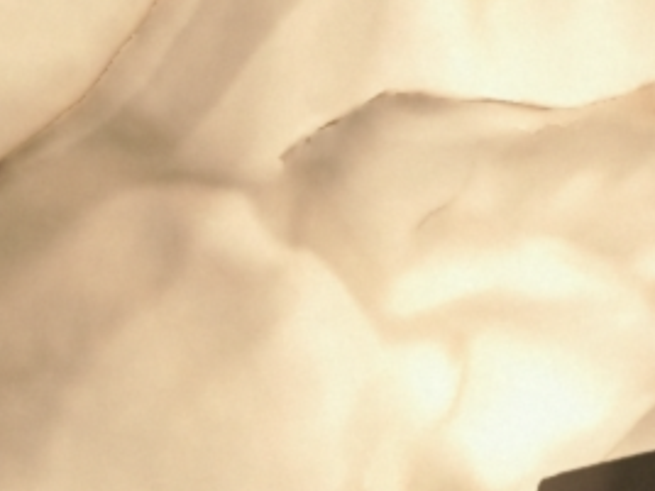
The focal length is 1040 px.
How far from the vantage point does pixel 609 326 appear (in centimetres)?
18.1

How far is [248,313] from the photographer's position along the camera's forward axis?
5.96 inches

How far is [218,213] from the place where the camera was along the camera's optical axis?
152mm

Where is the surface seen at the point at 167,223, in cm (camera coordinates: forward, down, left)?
(15.3, -0.3, 2.4)

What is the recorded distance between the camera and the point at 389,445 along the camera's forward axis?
6.14 inches

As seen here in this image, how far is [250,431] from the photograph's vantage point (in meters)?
0.15

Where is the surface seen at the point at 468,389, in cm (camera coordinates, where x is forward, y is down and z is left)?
(17.4, 2.4, -2.3)

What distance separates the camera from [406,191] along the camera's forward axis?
16.7 centimetres

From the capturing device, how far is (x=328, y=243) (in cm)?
15.9

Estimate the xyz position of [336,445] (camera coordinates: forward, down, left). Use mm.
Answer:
(146, 28, -1)

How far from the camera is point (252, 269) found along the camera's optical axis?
0.485 ft

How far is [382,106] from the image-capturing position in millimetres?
167
